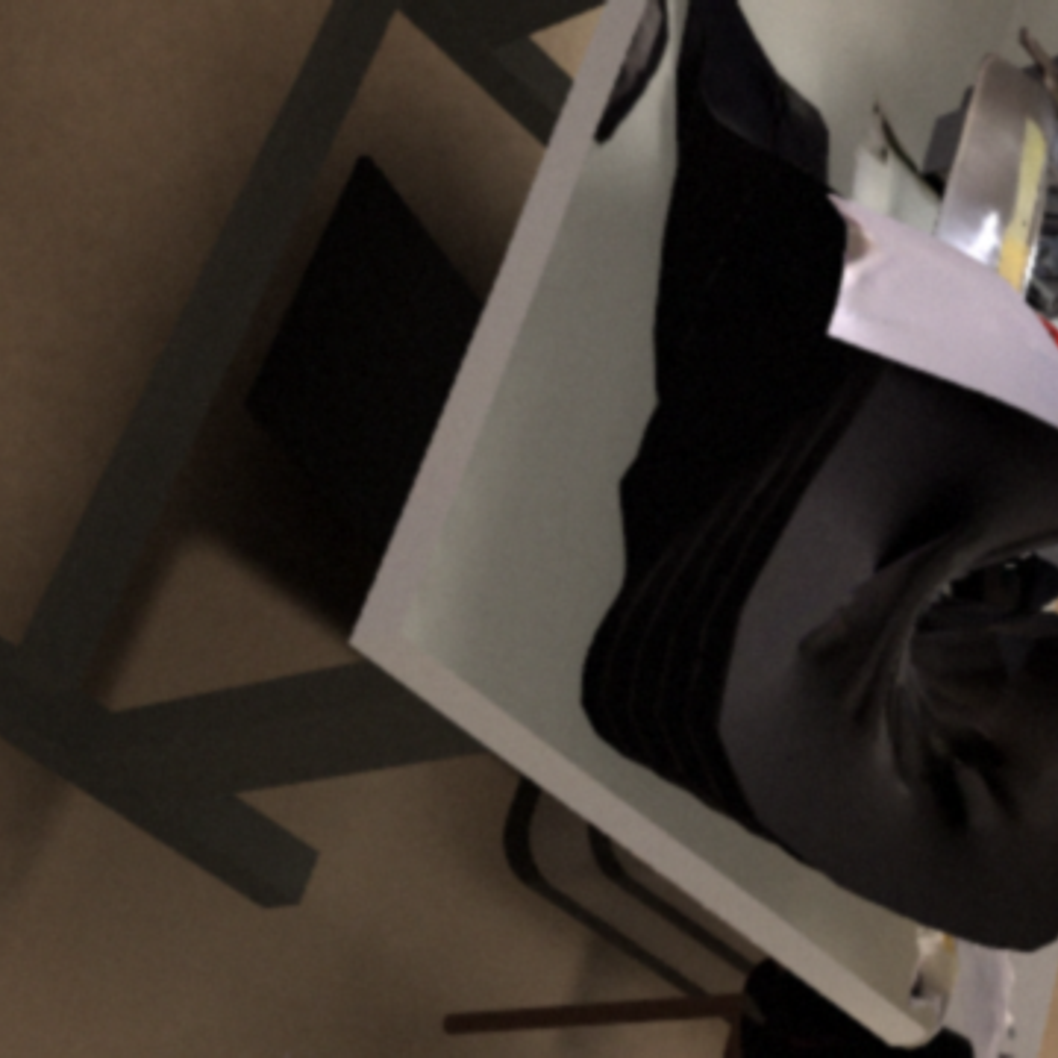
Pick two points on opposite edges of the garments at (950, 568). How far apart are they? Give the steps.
Real size ≈ 38.4 cm
Edge pixels: (899, 916), (995, 270)
Apparent size = √((995 - 899)² + (916 - 270)²) = 653 px
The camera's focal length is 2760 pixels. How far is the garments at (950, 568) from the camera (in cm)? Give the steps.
Depth = focal length · real size / apparent size = 2760 · 38.4 / 653 = 162.3 cm
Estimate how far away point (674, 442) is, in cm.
168.3
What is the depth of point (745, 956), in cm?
252.0
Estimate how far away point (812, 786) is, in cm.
156.7
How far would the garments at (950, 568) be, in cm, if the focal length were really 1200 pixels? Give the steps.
Depth = focal length · real size / apparent size = 1200 · 38.4 / 653 = 70.6 cm
